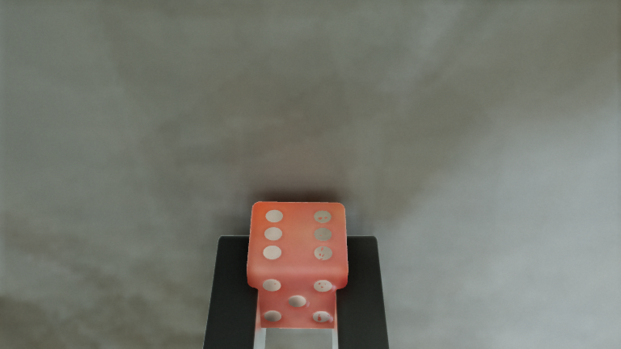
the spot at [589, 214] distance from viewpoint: 12.4 centimeters
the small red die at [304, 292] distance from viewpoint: 10.4 centimeters
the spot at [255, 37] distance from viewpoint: 9.2 centimeters
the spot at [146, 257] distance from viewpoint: 13.7 centimeters
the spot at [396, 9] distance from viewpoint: 8.8 centimeters
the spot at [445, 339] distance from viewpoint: 16.6 centimeters
